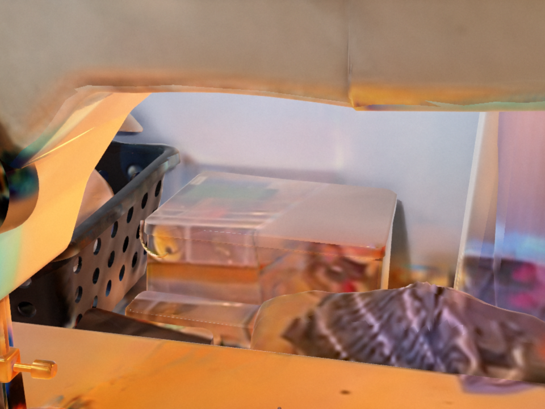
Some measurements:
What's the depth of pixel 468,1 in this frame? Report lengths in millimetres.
~100 millimeters
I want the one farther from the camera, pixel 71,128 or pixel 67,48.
pixel 71,128
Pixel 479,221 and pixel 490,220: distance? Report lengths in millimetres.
~7 millimeters
